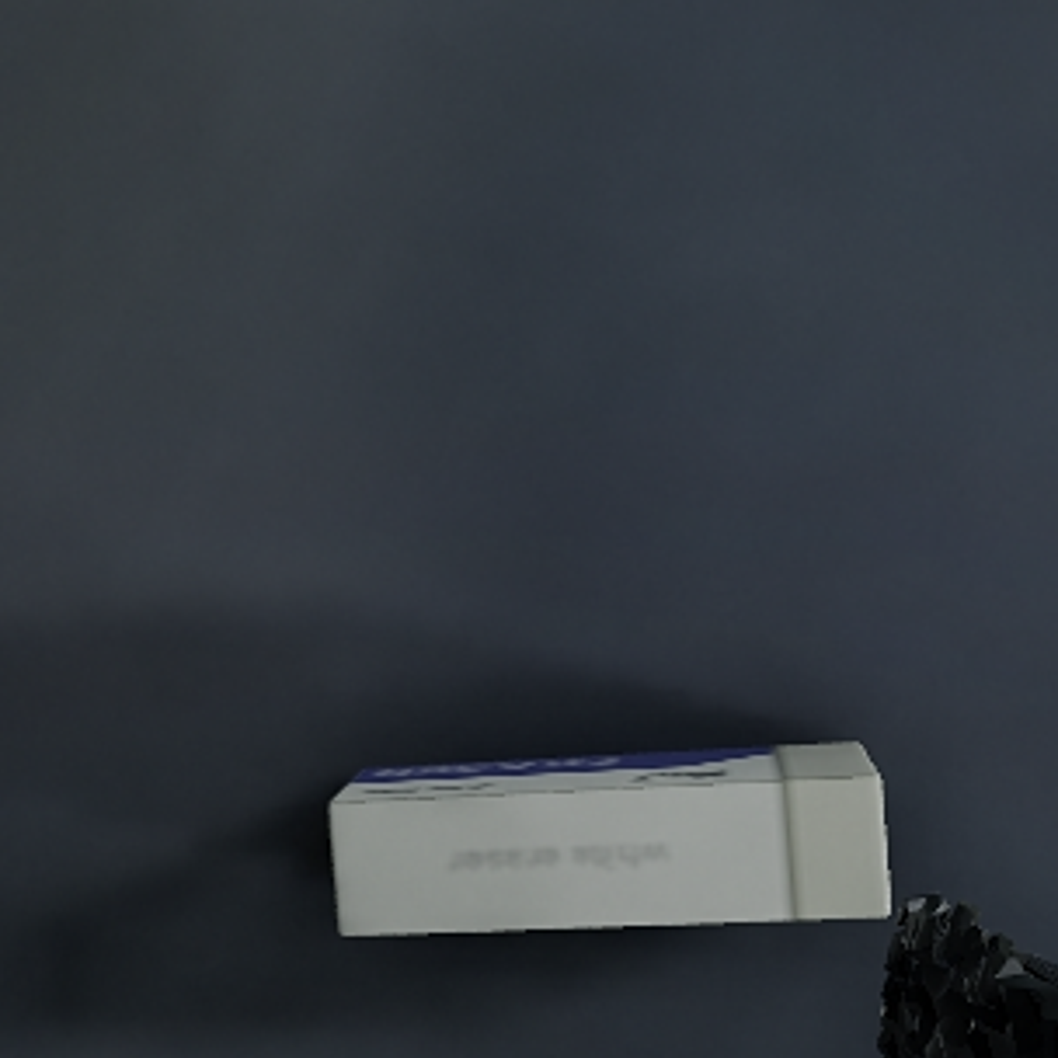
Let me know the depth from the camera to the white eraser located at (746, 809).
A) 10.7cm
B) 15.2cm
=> B
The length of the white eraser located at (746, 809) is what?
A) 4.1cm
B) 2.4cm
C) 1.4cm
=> A
